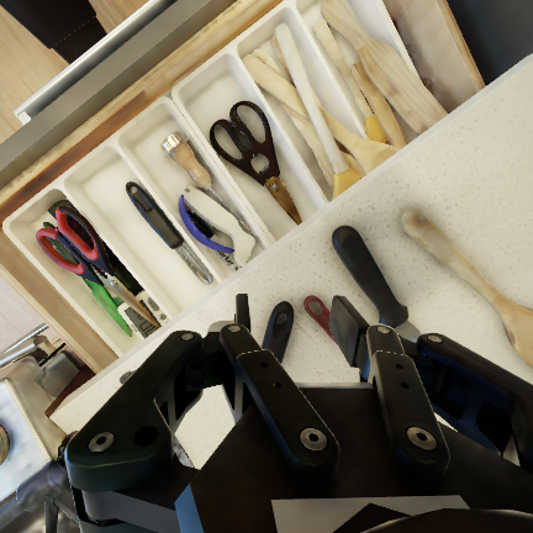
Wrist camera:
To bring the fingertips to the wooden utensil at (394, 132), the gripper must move 0.199 metres to the right, 0.127 metres up and 0.309 metres forward.
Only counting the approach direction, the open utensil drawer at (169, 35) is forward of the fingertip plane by 0.216 metres.
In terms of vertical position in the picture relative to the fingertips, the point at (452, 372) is further down.
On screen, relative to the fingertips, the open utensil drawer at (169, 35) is higher.
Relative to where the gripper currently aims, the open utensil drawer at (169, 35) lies 0.098 metres to the left and 0.209 metres up.
